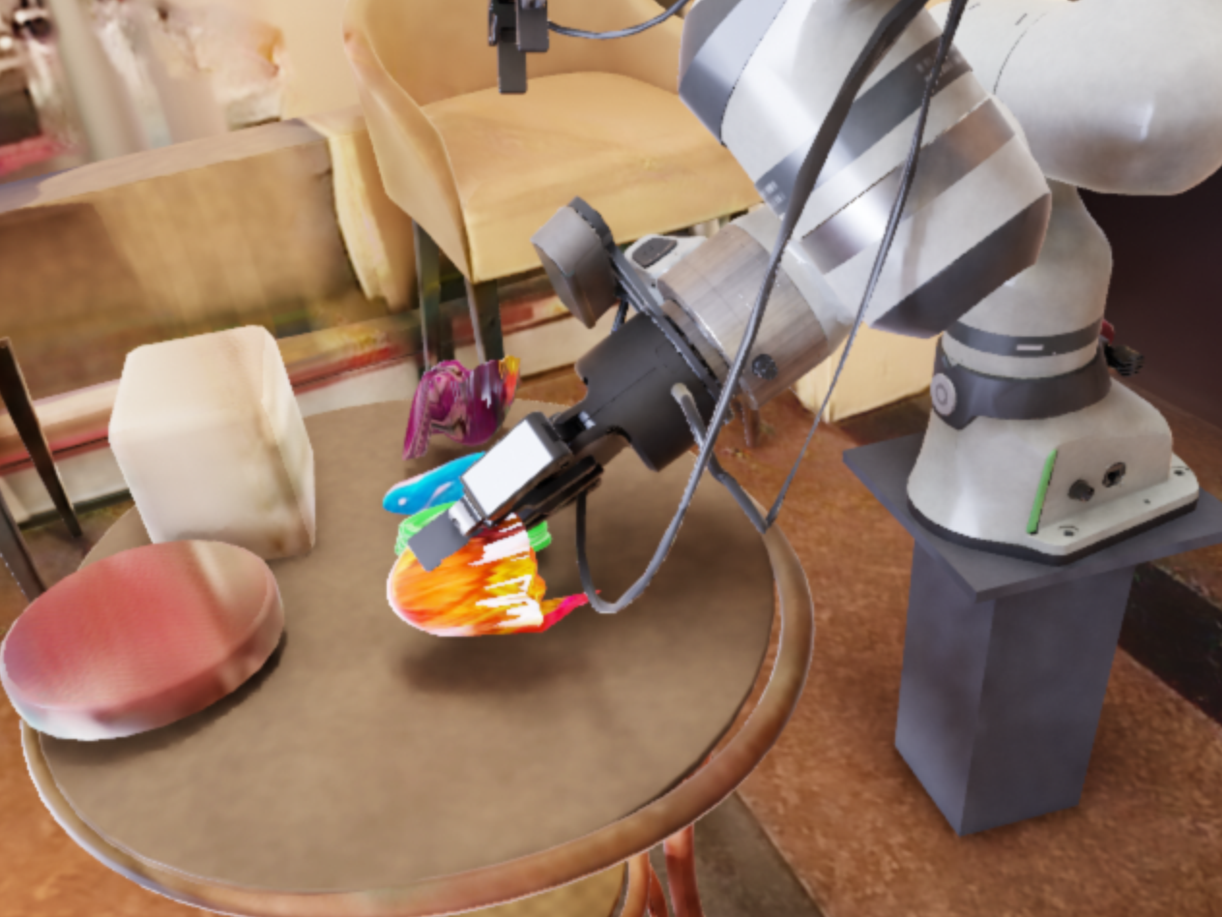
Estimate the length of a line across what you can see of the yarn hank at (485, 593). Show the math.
Physical span: about 5.4 cm
Opposite edges: (469, 541), (499, 634)
Span in pixels = sqrt((499 - 469)^2 + (634 - 541)^2) = 98 px
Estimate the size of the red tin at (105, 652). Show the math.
Physical span: about 15.3 cm
Opposite edges: (7, 692), (276, 585)
Span in pixels = sqrt((276 - 7)^2 + (692 - 585)^2) = 289 px
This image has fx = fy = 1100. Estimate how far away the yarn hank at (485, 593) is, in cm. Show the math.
Distance from the camera = focal length * physical span / span in pixels = 1100 * 5.4 / 98 = 60.6 cm
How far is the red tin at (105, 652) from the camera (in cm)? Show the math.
Distance from the camera = focal length * physical span / span in pixels = 1100 * 15.3 / 289 = 58.2 cm
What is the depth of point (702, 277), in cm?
54.8
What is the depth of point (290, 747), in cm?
58.0
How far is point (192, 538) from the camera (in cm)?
70.0
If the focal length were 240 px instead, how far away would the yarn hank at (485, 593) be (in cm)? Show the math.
Distance from the camera = focal length * physical span / span in pixels = 240 * 5.4 / 98 = 13.2 cm
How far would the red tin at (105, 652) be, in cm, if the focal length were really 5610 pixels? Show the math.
Distance from the camera = focal length * physical span / span in pixels = 5610 * 15.3 / 289 = 297.0 cm
